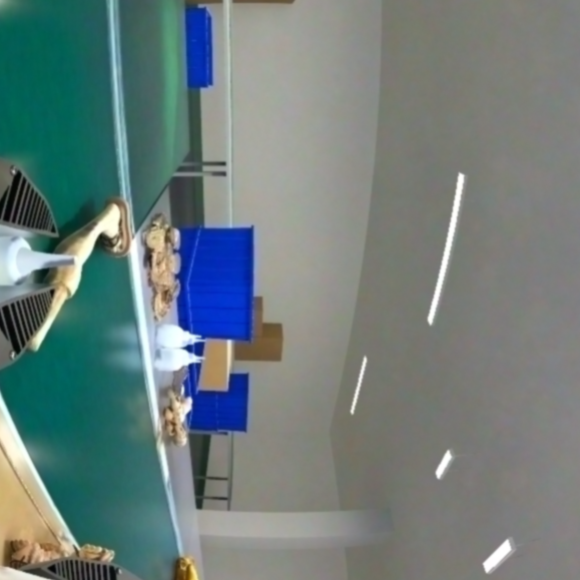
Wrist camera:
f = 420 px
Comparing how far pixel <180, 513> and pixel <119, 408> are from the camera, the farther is pixel <180, 513>.
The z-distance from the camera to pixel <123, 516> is 24.1 inches.
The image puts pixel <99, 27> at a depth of 17.0 inches.
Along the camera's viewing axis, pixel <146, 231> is 28.4 inches out.
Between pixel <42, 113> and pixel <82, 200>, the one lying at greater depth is pixel <82, 200>.
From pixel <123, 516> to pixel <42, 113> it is 25.1 inches.
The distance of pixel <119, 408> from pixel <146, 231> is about 12.5 inches.
